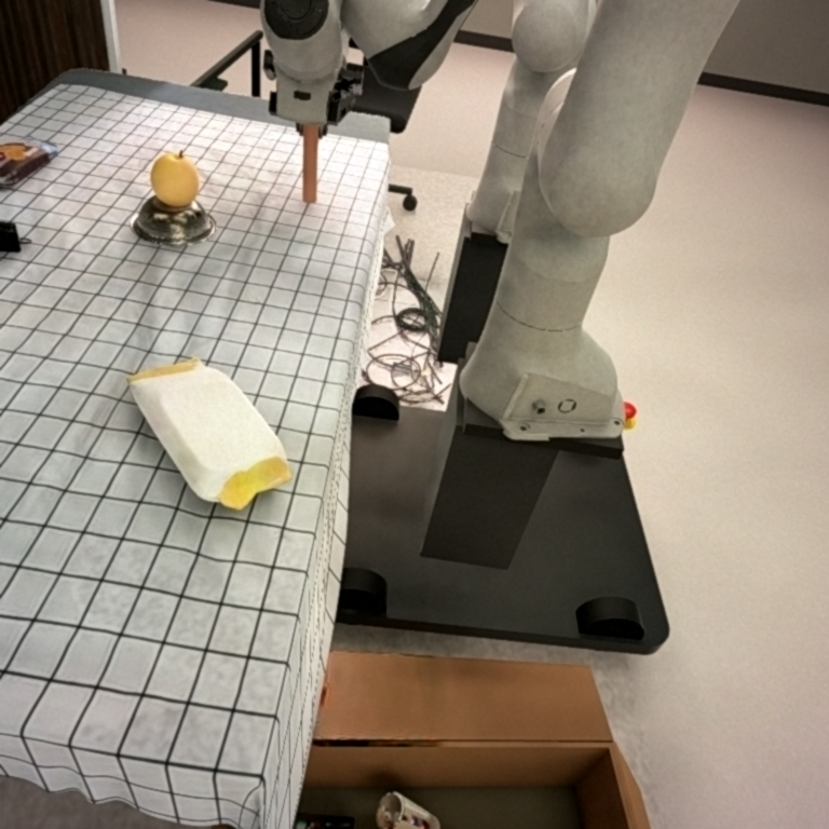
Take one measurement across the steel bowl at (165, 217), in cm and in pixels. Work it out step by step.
Physical size: about 13.3 cm
Edges: (132, 217), (216, 226)
Size in pixels = sqrt((216 - 132)^2 + (226 - 217)^2) = 84 px
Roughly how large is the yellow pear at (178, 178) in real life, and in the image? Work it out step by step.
Physical size: about 7.3 cm
Edges: (151, 185), (198, 174)
Size in pixels = sqrt((198 - 151)^2 + (185 - 174)^2) = 48 px
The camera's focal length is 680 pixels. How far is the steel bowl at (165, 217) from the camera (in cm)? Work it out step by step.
Depth = focal length * physical size / size in pixels = 680 * 13.3 / 84 = 107.7 cm
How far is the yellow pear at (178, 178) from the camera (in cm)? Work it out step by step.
Depth = focal length * physical size / size in pixels = 680 * 7.3 / 48 = 103.4 cm
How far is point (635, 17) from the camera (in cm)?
57.0
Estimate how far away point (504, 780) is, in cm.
87.4
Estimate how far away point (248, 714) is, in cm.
57.0
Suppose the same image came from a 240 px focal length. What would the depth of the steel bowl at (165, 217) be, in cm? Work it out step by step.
Depth = focal length * physical size / size in pixels = 240 * 13.3 / 84 = 38.0 cm
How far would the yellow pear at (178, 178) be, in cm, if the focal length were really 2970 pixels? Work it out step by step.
Depth = focal length * physical size / size in pixels = 2970 * 7.3 / 48 = 451.7 cm
